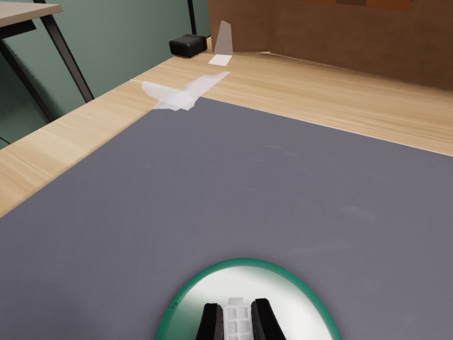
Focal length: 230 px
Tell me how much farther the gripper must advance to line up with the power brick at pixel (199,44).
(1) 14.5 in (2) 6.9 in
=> (1) 14.5 in
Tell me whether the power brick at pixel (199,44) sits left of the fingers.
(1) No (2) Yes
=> (2) Yes
